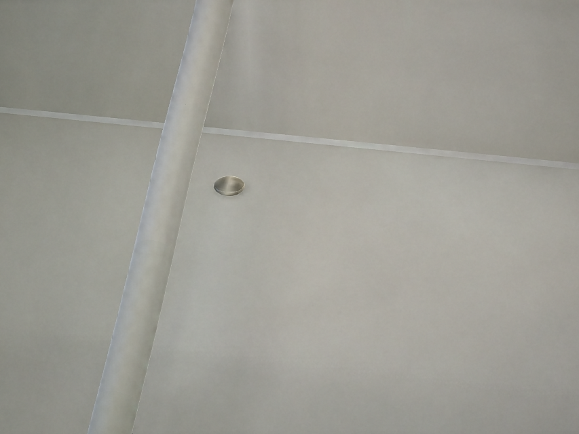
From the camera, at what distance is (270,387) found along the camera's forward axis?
1.536ft

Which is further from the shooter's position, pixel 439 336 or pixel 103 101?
pixel 103 101

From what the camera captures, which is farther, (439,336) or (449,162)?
(449,162)

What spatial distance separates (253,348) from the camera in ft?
1.574

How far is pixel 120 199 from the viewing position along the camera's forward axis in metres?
0.530

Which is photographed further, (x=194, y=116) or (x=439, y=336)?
(x=439, y=336)

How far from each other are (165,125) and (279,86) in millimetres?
178

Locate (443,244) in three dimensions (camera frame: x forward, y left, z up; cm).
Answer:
(51.2, -4.7, -0.8)

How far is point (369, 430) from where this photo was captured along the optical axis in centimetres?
45.6

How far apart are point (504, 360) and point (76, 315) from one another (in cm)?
12.4

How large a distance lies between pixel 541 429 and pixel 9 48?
21.5 cm

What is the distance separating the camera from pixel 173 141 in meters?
0.360

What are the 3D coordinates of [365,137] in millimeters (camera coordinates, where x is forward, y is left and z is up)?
(547, -25, 26)

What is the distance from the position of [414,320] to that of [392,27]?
0.093 meters

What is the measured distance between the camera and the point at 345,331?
484 mm

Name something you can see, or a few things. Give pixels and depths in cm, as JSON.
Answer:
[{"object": "white cable", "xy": [205, 48], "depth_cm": 37.2}]

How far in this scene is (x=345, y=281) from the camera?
0.500 m

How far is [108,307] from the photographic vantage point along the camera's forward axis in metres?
0.493
